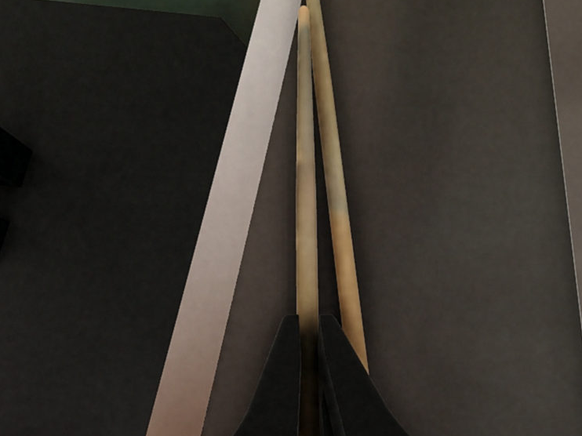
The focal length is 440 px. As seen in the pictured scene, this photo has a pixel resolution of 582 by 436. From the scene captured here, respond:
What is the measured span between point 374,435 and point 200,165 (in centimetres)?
50.8

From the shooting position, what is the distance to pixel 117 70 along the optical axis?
0.58 meters

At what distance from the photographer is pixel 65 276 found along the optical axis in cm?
50.8

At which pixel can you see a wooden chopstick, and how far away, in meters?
[307, 283], 0.103 meters

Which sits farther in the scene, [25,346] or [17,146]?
[17,146]

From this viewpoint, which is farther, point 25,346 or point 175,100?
point 175,100

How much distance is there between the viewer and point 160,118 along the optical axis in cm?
56.3

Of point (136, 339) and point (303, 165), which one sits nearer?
point (303, 165)

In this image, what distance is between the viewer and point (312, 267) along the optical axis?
105mm

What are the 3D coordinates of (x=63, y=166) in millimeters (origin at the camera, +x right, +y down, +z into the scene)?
(-285, -64, 546)

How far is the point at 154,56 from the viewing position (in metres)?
0.59

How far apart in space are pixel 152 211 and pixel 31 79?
0.844 feet

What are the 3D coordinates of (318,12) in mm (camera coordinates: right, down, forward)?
(8, -63, 133)

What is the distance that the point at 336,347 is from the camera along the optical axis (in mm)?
82

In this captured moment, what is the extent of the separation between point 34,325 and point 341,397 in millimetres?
526

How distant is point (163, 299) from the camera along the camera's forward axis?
0.50m

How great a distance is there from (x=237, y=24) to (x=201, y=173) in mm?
500

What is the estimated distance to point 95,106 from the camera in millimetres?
569
